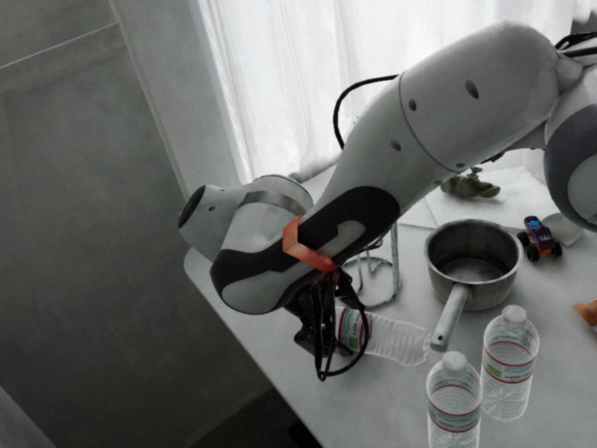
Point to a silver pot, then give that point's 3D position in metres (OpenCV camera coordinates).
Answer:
(467, 269), at (0.298, 0.081, 0.952)

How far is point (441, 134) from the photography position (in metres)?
0.455

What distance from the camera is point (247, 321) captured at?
37.56 inches

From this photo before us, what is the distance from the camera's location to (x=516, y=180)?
1.122 meters

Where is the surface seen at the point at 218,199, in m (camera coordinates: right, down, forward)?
(-0.102, -0.031, 0.678)

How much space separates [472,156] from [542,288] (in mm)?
530

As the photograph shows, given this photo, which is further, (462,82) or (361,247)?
(361,247)

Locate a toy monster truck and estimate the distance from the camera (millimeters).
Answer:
(540, 236), 933 millimeters

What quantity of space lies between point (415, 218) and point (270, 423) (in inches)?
34.41

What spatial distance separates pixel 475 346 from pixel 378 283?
20.3 centimetres

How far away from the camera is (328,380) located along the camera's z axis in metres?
0.835

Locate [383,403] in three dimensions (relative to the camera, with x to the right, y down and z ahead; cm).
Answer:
(12.5, 26.4, 78.9)

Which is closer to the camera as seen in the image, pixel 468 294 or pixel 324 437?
pixel 324 437

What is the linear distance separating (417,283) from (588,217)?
574mm

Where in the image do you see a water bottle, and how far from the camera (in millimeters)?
[446, 407], 611 millimeters

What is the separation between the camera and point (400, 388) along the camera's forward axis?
804 millimetres

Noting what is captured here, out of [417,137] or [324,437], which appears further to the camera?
[324,437]

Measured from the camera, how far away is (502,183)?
1.120m

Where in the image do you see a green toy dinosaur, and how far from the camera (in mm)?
(471, 187), 1061 mm

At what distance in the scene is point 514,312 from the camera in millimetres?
637

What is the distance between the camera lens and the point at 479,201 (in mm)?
1081

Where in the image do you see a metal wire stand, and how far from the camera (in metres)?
(397, 274), 0.915 metres
